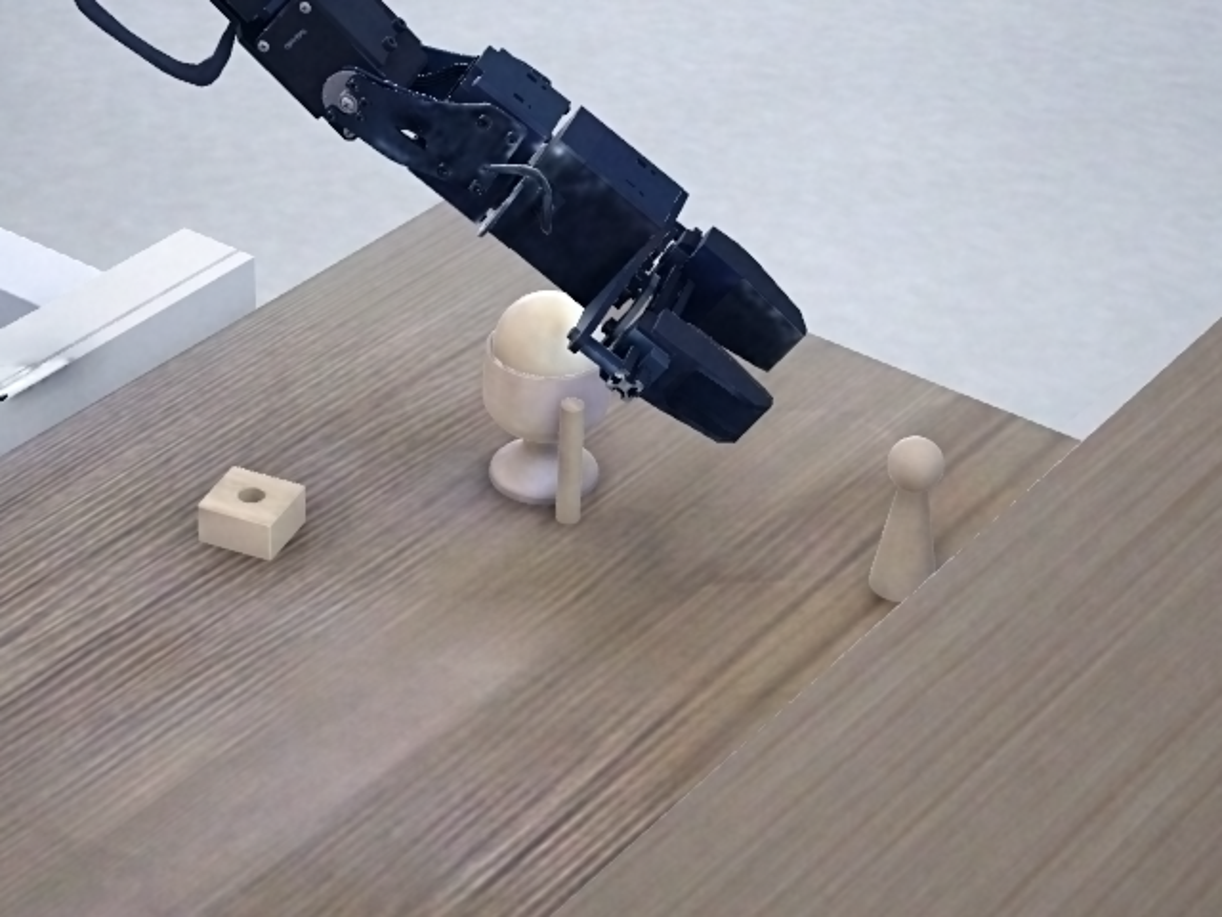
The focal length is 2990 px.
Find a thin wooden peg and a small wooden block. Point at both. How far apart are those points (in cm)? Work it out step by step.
Thin wooden peg: pixel (566, 457), depth ≈ 109.1 cm
Small wooden block: pixel (224, 522), depth ≈ 107.9 cm
Difference in the image plane ≈ 12.6 cm
Depth difference = 109.1 - 107.9 = 1.2 cm
Distance = √(difference in the image plane² + depth difference²) = √(12.6² + 1.2²) = 12.7 cm
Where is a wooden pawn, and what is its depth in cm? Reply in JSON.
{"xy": [905, 570], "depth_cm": 107.0}
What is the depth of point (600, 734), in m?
1.005
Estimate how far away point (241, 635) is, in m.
1.043
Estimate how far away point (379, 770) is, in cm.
98.4
